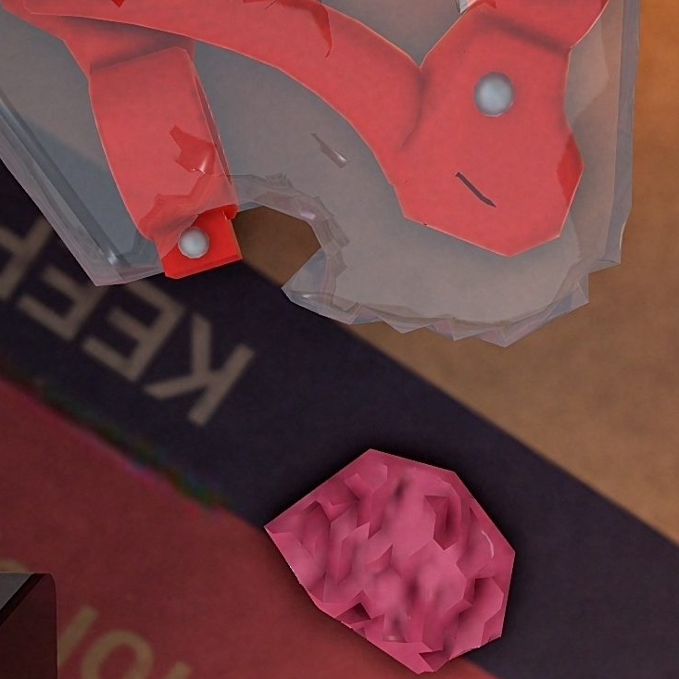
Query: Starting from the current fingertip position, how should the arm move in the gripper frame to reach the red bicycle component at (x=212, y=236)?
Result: Expressed in the hand's own frame, the displacement to the red bicycle component at (x=212, y=236) is 4 cm to the left, 5 cm up and 8 cm forward.
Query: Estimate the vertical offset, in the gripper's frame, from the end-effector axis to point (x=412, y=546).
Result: For the arm to point straight at point (x=412, y=546), its up/down shift in the gripper's frame is 3 cm down.
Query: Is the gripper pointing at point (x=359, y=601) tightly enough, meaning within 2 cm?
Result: No.
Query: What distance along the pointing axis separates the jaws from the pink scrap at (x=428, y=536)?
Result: The gripper's remaining advance to be level with the pink scrap at (x=428, y=536) is 11 cm.
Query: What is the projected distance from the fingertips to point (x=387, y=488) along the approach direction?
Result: The axial distance from the jaws to point (x=387, y=488) is 11 cm.
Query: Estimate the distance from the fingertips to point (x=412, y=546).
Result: The gap from the gripper tips to point (x=412, y=546) is around 11 cm.
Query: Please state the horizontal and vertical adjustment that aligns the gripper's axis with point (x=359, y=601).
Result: The sideways and vertical offset from the gripper's axis to point (x=359, y=601) is 1 cm to the left and 4 cm down.
